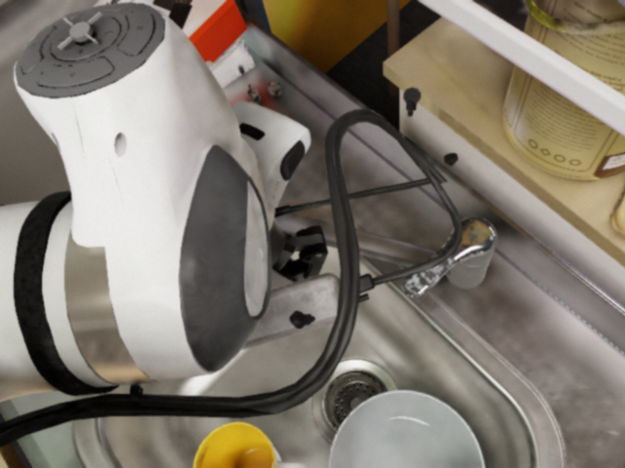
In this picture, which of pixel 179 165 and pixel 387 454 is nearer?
pixel 179 165

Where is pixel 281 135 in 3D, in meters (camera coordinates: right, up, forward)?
(-0.022, 0.070, 0.387)

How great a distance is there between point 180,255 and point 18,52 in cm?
81.4

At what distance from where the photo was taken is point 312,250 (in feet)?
1.526

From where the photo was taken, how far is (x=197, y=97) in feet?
0.854

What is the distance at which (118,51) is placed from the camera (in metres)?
0.232

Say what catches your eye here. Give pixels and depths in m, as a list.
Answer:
- white carton (236,62): 0.766 m
- tap (470,275): 0.567 m

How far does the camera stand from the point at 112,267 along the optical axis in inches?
8.93

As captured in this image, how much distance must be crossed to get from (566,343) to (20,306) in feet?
1.704

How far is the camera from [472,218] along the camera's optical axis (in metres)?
0.533

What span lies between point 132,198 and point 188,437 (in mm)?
580

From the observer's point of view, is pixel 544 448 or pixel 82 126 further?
pixel 544 448

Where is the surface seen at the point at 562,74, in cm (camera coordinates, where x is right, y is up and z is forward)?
(16.8, 10.7, 36.0)

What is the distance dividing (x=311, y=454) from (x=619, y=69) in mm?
555

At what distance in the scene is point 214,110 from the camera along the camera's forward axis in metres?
0.276

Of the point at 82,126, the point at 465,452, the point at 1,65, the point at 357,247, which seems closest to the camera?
the point at 82,126

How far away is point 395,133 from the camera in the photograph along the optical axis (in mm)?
351

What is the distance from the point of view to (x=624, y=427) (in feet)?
1.717
